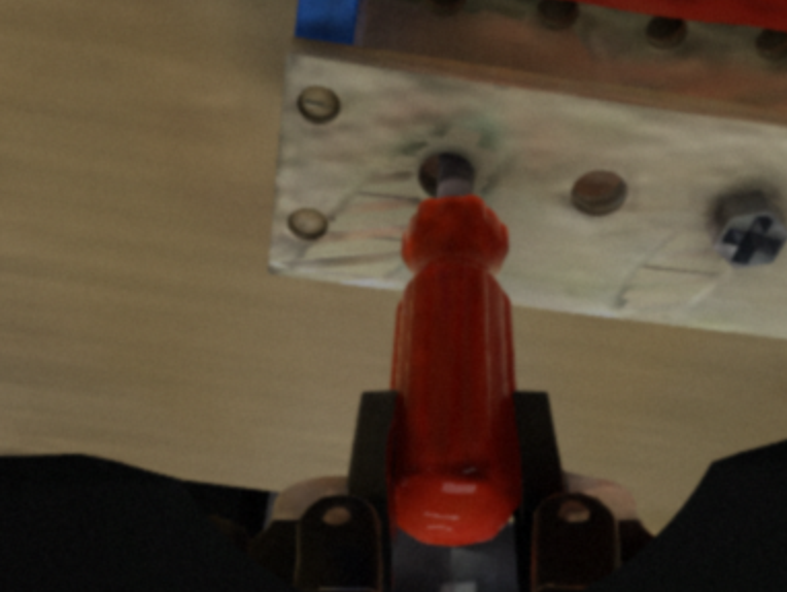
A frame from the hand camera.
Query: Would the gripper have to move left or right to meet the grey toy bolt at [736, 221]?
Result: Right.
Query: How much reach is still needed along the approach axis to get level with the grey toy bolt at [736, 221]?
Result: 6.9 cm.
